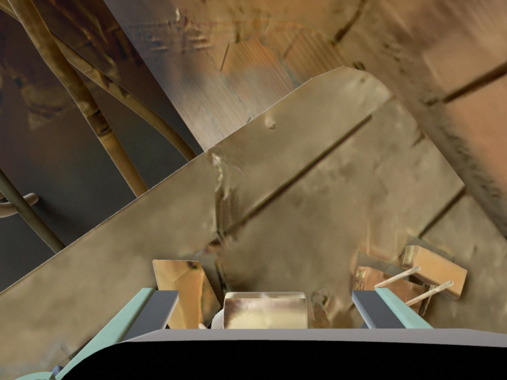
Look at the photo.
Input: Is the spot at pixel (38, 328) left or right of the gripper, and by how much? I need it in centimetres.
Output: About 13.0 centimetres left, I think.
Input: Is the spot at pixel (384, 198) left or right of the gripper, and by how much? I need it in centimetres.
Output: About 10.1 centimetres right, I think.
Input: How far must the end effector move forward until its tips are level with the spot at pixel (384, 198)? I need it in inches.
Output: The spot at pixel (384, 198) is 6.7 inches ahead.
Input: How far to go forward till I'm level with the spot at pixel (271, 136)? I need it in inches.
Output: 6.4 inches ahead.
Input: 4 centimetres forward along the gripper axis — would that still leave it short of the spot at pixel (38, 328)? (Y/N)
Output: Y
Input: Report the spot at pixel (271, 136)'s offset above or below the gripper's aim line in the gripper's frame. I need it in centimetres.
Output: Go 6.2 centimetres up.
